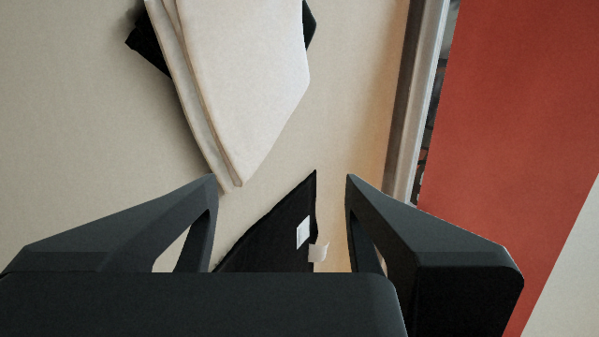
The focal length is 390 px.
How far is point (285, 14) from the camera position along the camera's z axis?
30.3cm

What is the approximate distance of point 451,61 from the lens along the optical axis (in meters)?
0.768

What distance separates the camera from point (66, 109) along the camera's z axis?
19.7 centimetres

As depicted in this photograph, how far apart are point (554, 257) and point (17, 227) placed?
957 millimetres

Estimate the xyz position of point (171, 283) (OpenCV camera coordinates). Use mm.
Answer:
(-22, 19, 66)

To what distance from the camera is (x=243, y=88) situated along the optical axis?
0.289 metres

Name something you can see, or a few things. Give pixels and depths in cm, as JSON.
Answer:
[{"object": "folded black towel", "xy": [139, 36], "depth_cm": 22.0}]

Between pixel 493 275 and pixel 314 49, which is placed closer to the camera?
pixel 493 275

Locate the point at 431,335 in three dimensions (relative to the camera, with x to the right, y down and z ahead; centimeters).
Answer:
(2.7, 3.4, 7.9)

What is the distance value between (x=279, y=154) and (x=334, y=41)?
15.6 cm

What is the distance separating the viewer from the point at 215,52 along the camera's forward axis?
252 mm

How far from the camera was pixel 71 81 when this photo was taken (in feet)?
0.640

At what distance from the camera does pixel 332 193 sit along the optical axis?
60.4 centimetres

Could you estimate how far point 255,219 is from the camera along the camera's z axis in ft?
1.323

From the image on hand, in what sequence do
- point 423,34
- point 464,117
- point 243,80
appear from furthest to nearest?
point 464,117
point 423,34
point 243,80

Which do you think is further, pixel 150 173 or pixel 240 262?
pixel 240 262

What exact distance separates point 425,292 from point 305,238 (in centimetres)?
46.7

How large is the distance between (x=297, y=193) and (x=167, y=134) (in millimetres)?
229
